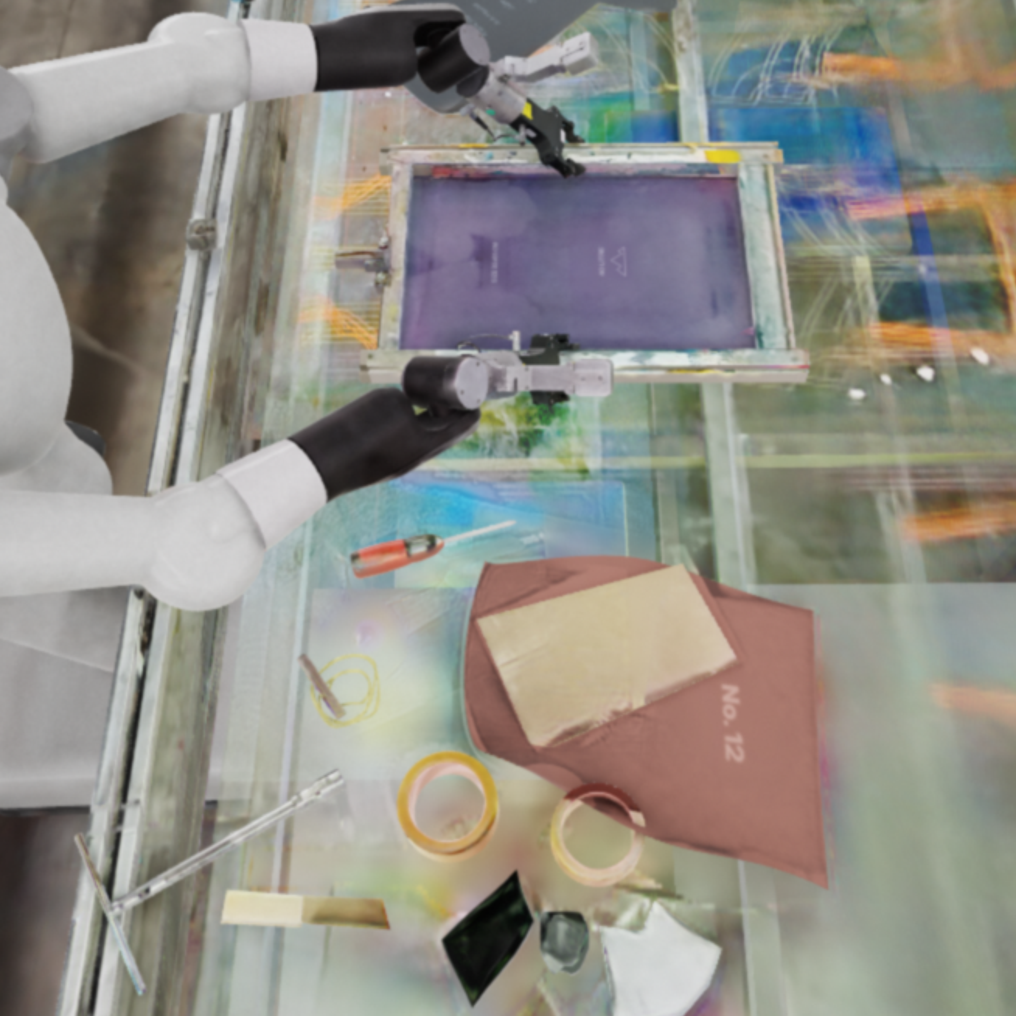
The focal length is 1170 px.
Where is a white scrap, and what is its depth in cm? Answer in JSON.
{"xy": [661, 963], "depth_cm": 120.8}
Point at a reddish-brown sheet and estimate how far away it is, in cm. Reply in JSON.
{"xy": [712, 794], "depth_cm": 128.5}
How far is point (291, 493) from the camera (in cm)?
116.6
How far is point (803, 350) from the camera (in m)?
1.512
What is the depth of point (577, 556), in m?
1.424
